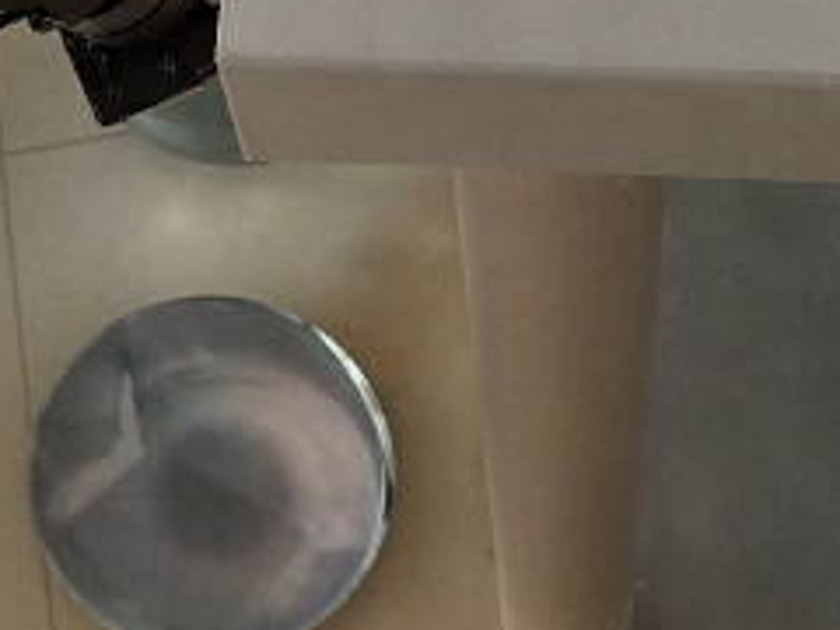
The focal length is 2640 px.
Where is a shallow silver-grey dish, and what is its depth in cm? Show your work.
Pixel: (239, 463)
Edge pixels: (80, 348), (339, 607)
Size in the image = sqrt((339 - 80)^2 + (607 - 348)^2) = 366 px
Actual size ≈ 16.7 cm
Depth = focal length * actual size / size in the image = 2640 * 16.7 / 366 = 120.5 cm
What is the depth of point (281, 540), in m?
1.21
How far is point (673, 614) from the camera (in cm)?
97.8
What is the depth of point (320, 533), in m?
1.20
